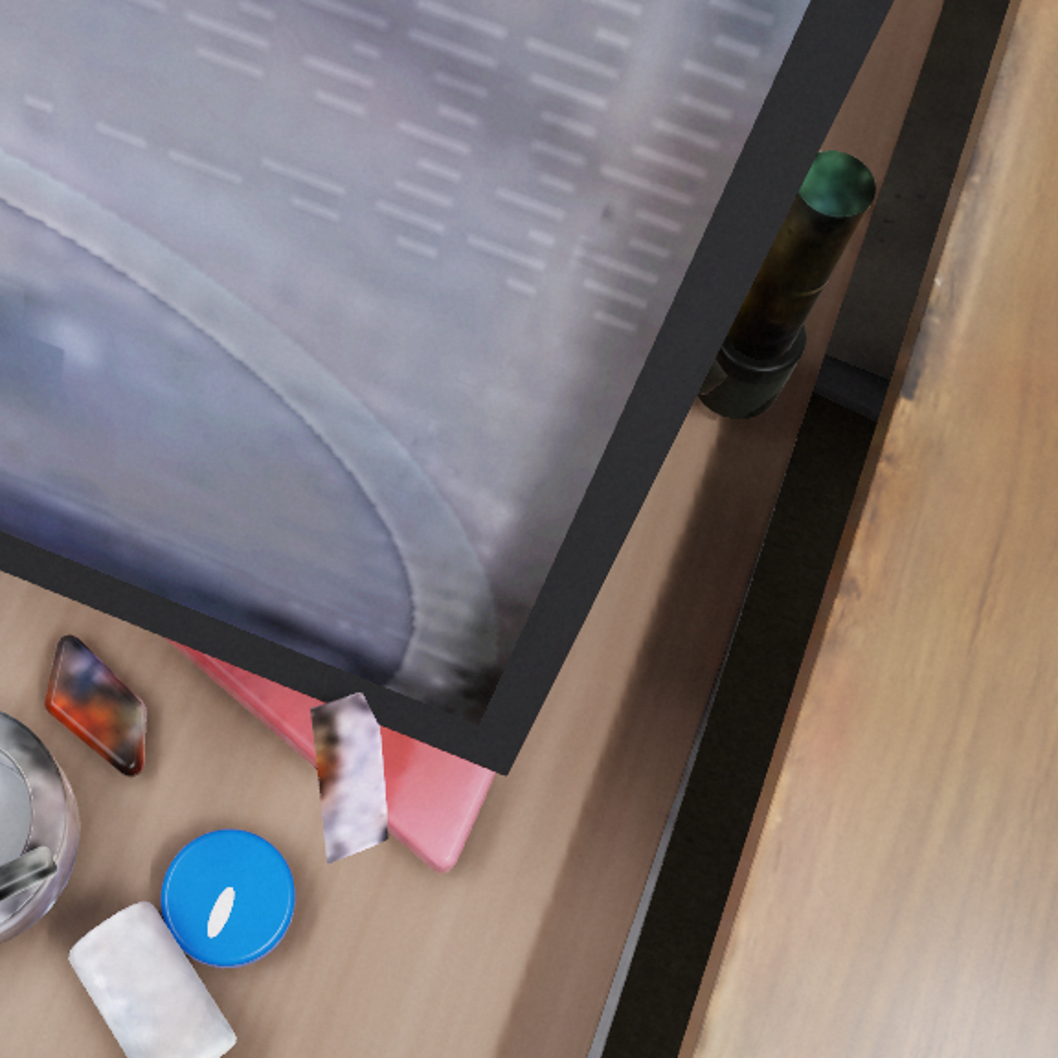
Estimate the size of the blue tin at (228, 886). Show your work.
Real span ≈ 6.3 cm
Opposite edges: (228, 828), (228, 967)
Span in the image = 967 − 828 = 139 px
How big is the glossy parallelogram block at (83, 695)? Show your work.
Real span ≈ 6.6 cm
Opposite edges: (51, 663), (145, 756)
Span in the image = √((145 − 51)² + (756 − 663)²) = 132 px
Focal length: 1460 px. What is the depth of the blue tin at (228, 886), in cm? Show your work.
Depth = focal length × real span ÷ span in the image = 1460 × 6.3 ÷ 139 = 66.2 cm
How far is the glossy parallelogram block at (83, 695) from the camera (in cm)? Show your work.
Depth = focal length × real span ÷ span in the image = 1460 × 6.6 ÷ 132 = 73.0 cm
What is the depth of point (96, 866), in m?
0.694
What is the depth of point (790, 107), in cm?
37.1
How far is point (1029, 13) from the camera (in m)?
0.767
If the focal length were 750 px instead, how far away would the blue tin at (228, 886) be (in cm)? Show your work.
Depth = focal length × real span ÷ span in the image = 750 × 6.3 ÷ 139 = 34.0 cm
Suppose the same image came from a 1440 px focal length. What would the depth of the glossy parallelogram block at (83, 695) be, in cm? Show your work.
Depth = focal length × real span ÷ span in the image = 1440 × 6.6 ÷ 132 = 72.0 cm
